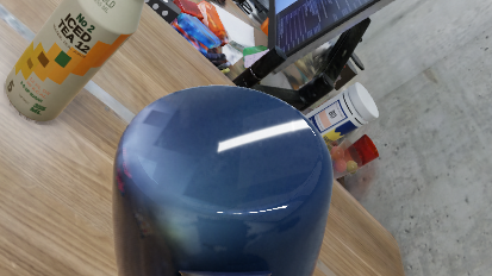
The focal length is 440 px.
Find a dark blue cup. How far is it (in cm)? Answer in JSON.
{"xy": [200, 270], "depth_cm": 12.3}
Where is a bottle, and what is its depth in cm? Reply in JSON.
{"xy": [87, 43], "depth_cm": 33.8}
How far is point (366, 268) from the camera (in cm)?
76.3
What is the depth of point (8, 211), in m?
0.326
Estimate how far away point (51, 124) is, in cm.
41.3
